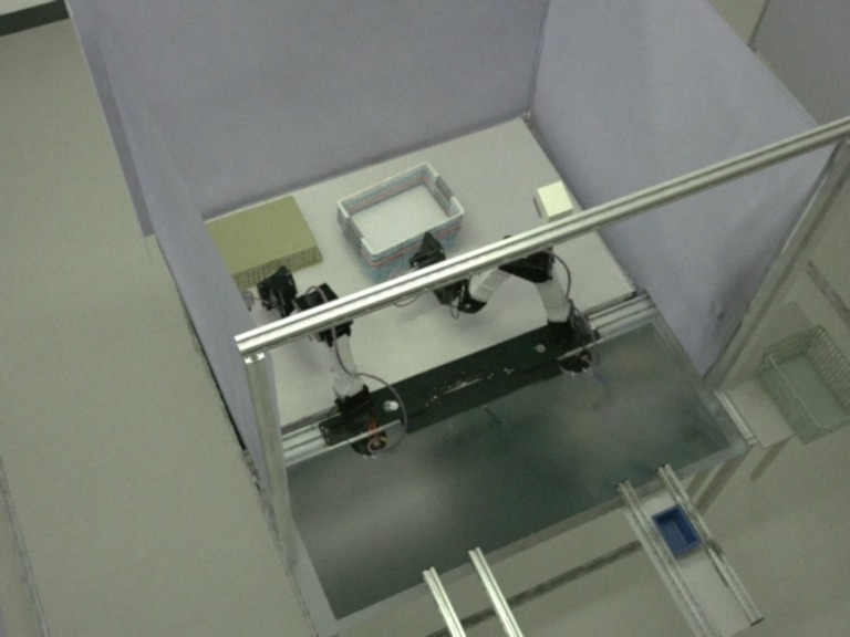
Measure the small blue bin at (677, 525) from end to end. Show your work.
Real span ≈ 10.8 cm
Opposite edges: (664, 510), (688, 548)
Span in pixels = √((688 − 664)² + (548 − 510)²) = 45 px
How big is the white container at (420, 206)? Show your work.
Real span ≈ 30.4 cm
Opposite edges: (353, 230), (448, 186)
Span in pixels = √((448 − 353)² + (230 − 186)²) = 105 px
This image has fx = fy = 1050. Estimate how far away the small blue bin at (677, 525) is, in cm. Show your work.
Depth = focal length × real span ÷ span in pixels = 1050 × 10.8 ÷ 45 = 252.0 cm
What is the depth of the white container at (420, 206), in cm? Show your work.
Depth = focal length × real span ÷ span in pixels = 1050 × 30.4 ÷ 105 = 304.0 cm
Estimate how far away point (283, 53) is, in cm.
265.4
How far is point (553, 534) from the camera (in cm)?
257.9
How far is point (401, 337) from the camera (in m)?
2.86
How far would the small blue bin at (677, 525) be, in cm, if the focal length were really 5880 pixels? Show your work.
Depth = focal length × real span ÷ span in pixels = 5880 × 10.8 ÷ 45 = 1411.2 cm
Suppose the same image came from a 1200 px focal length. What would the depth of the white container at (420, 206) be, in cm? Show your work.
Depth = focal length × real span ÷ span in pixels = 1200 × 30.4 ÷ 105 = 347.4 cm
